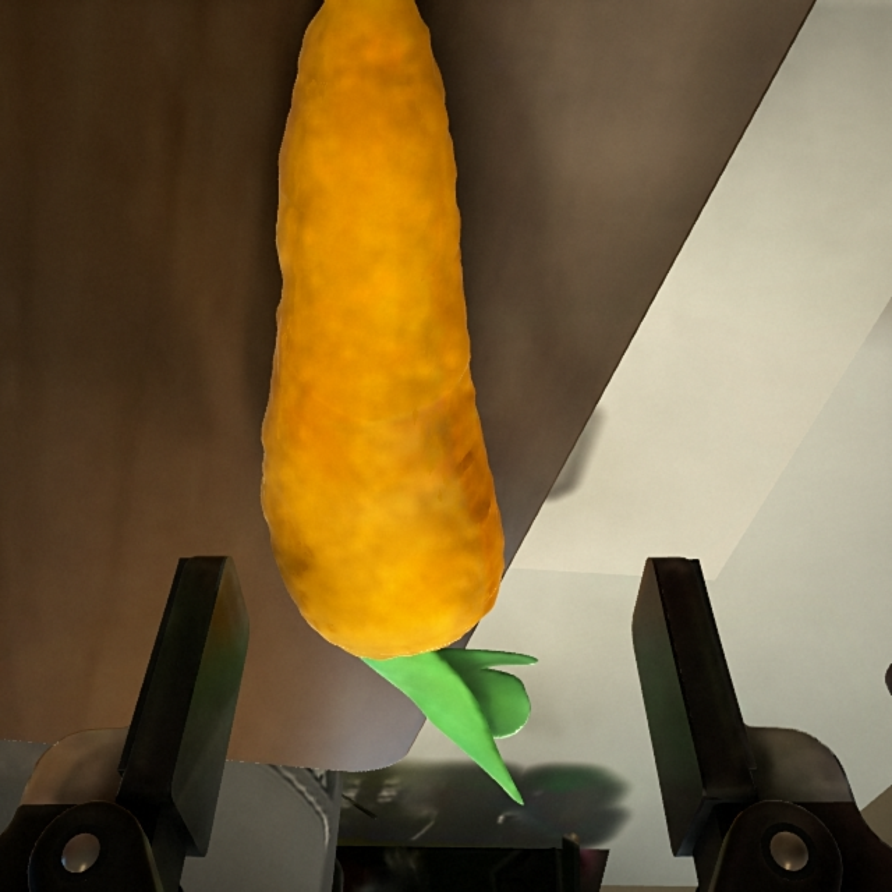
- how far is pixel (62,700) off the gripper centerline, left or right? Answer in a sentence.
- Relative to the jaws, the side-to-side position of pixel (62,700) is 101 millimetres to the left.
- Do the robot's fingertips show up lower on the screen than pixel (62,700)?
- No.
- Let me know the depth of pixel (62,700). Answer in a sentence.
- The camera sees pixel (62,700) at a depth of 223 millimetres.
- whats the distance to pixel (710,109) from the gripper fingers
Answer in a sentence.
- Pixel (710,109) is located 79 millimetres from the end effector's fingertips.
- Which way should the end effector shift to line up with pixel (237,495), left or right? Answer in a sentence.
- Horizontally, pixel (237,495) is offset from the gripper to the left.
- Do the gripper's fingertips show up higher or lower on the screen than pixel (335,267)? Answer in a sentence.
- The gripper's fingertips are lower in the photo.
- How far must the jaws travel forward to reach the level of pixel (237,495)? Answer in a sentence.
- The axial distance from the jaws to pixel (237,495) is 28 millimetres.
